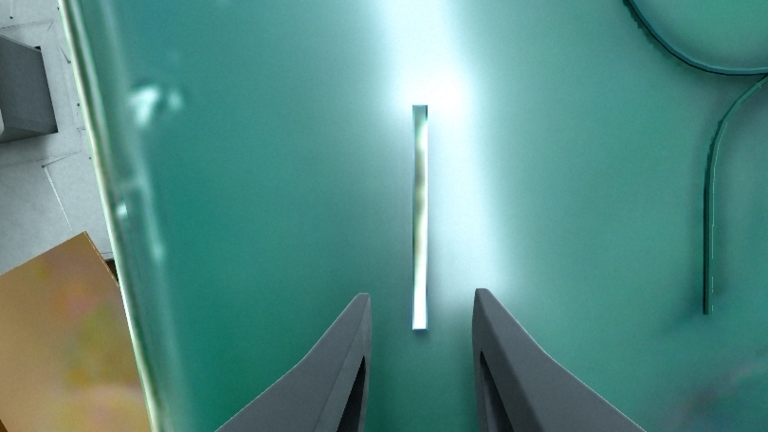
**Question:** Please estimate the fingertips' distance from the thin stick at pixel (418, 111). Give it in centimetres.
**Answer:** 7.2cm

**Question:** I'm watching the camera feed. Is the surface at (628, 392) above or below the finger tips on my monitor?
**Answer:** Below

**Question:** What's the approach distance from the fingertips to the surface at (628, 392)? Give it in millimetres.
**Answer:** 21mm

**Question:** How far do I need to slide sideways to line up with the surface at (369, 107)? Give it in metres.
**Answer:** Left by 0.018m

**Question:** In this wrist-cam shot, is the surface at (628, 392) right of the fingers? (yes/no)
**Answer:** Yes

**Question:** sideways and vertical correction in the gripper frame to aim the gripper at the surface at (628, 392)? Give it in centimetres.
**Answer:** Right by 7.4cm / down by 6.1cm

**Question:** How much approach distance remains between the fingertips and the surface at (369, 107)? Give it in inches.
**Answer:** 2.8in

